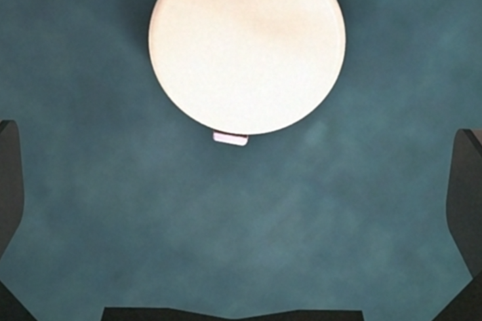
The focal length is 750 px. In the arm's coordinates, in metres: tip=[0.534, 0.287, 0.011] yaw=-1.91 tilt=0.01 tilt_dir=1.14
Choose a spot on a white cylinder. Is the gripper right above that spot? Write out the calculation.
White cylinder: at (253, 63)
Spot straight below the gripper: (241, 69)
Error right in the image ≈ 0.002 m
Error up in the image ≈ 0.002 m
Image right, in the arm's axes = (cos(yaw), sin(yaw)) = (cos(-1.91), sin(-1.91)) = (-0.333, -0.943)
Image up, in the arm's axes = (-sin(yaw), cos(yaw)) = (0.943, -0.333)
Move = error right × image right + error up × image up = 0.002 × (-0.333, -0.943) + 0.002 × (0.943, -0.333) = (0.001, -0.003) m
Target = tip + move = (0.534, 0.287) + (0.001, -0.003) = (0.535, 0.284) m
Distance to move = √(0.001² + (-0.003)²) = 0.003 m
Lined up (within 0.02 m)? 0.003 < 0.02, so yes
